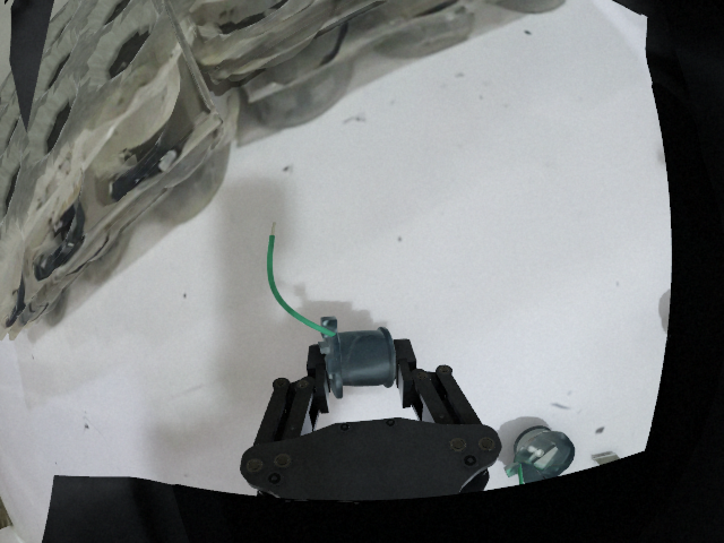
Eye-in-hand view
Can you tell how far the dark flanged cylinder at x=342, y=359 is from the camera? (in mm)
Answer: 155 millimetres
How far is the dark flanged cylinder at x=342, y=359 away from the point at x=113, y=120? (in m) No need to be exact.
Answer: 0.29 metres
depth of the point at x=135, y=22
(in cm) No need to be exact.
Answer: 27 centimetres
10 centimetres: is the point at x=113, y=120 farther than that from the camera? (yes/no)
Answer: Yes
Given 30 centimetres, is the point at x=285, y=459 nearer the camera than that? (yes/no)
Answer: Yes
